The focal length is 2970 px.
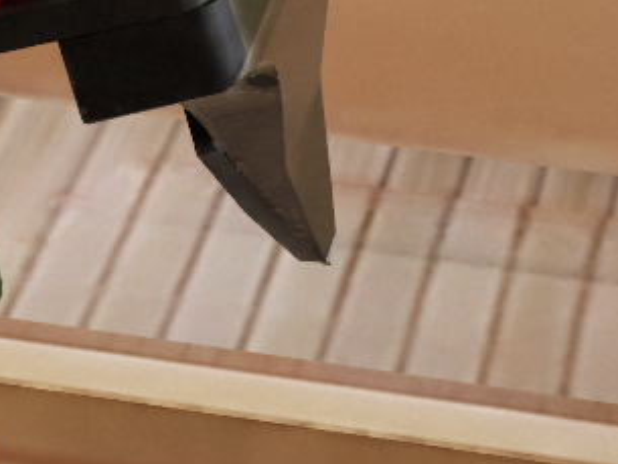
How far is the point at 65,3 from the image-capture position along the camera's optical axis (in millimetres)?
372

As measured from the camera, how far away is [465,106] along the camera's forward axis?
125.4 centimetres

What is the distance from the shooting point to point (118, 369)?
0.87m

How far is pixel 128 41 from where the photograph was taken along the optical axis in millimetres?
373

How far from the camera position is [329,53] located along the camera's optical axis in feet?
4.11

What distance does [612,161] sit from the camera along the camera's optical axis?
125.6 centimetres

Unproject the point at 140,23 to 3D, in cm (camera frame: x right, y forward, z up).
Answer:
(-2.1, 37.2, 2.6)

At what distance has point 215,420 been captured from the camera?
0.85 m

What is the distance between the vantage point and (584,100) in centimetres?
124.1

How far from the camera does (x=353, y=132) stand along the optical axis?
1273mm

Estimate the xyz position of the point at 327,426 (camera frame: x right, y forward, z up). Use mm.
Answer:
(5, 847, -56)

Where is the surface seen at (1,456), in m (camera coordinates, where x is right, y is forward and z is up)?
(-0.091, 0.877, -0.066)
